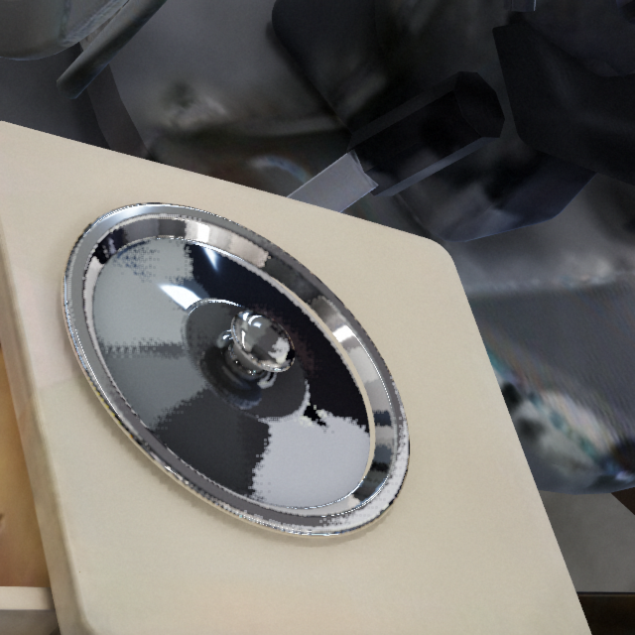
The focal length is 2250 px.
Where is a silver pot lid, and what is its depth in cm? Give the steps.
Location: (247, 446)
Edges: (89, 223), (382, 516)
Size in pixels = sqrt((382 - 89)^2 + (516 - 223)^2) = 414 px
Real size: about 9.8 cm
Depth = focal length * real size / size in pixels = 2250 * 9.8 / 414 = 53.3 cm
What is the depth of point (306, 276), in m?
0.57
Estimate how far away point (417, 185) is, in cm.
139.5
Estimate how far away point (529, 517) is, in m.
0.57
